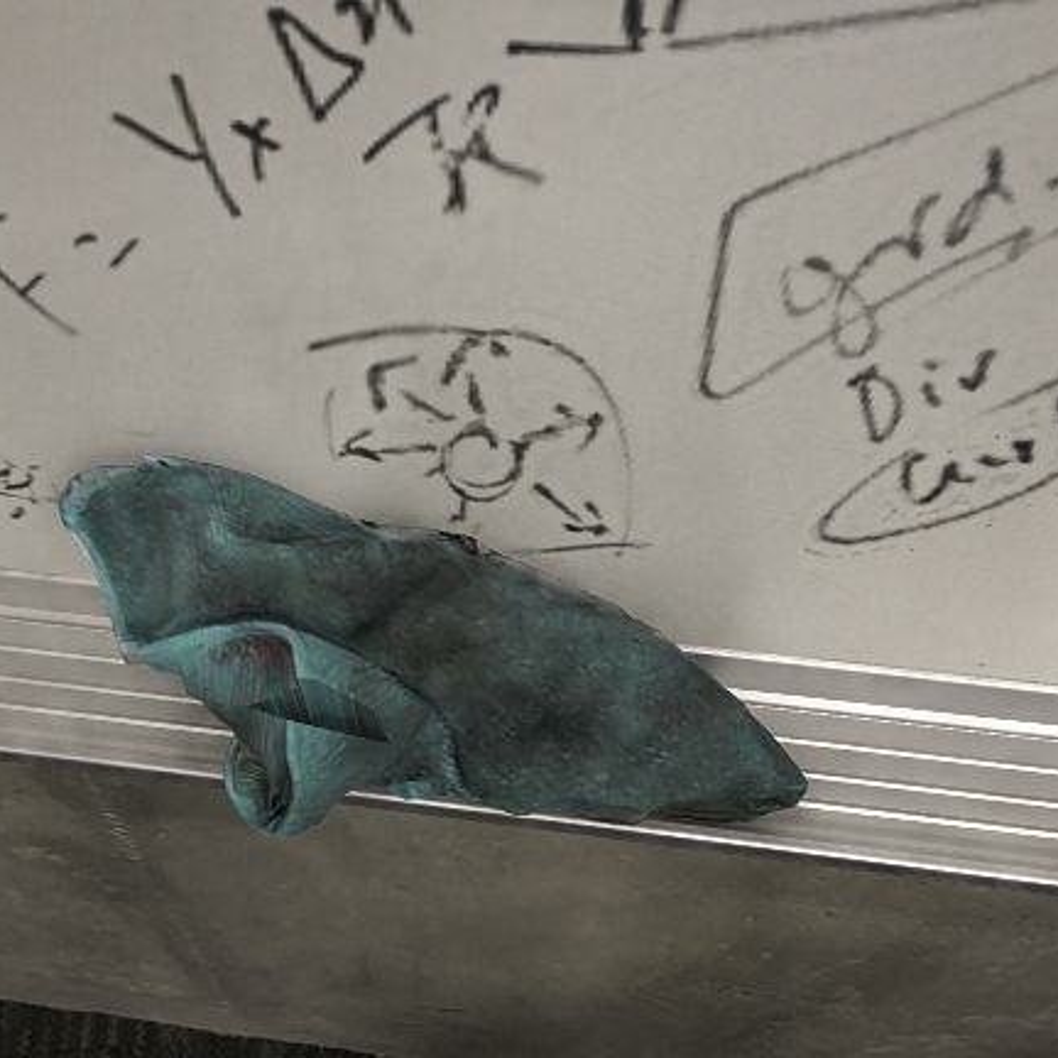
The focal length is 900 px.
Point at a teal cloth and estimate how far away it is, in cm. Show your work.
Position in the image: (209, 559)
Edges: (105, 611), (795, 807)
Size in the image = √((795 − 105)² + (807 − 611)²) = 717 px
Physical size ≈ 24.8 cm
Distance = focal length × physical size / size in the image = 900 × 24.8 / 717 = 31.1 cm
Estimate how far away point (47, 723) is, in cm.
34.7
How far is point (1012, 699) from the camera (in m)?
0.338
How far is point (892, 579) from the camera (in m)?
0.302
